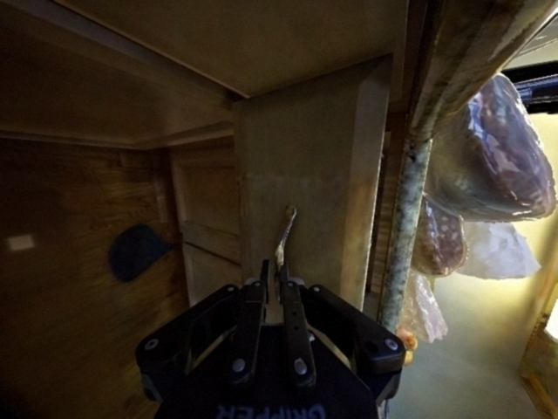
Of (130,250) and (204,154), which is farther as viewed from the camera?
(130,250)

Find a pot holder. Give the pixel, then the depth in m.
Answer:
(128, 264), 0.701 m

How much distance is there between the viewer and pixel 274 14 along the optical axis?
8.8cm

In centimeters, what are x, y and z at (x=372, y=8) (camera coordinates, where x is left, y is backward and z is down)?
(-4.7, -8.6, -10.2)

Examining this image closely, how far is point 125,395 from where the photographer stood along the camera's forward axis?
759 millimetres

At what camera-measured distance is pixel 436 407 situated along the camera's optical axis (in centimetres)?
89.5

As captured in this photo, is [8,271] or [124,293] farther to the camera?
[124,293]

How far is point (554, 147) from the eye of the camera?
0.564m

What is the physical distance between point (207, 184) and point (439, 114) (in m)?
0.580

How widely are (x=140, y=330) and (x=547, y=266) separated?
1641 millimetres

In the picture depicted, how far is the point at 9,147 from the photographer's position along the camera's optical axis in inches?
18.25

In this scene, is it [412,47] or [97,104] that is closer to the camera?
[412,47]

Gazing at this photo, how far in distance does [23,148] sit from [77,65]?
675mm

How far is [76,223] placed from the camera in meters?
0.579

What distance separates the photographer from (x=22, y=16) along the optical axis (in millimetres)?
93

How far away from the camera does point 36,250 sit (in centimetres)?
51.9

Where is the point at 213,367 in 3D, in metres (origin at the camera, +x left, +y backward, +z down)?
(0.029, -0.075, 0.069)

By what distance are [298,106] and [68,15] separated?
0.153 metres
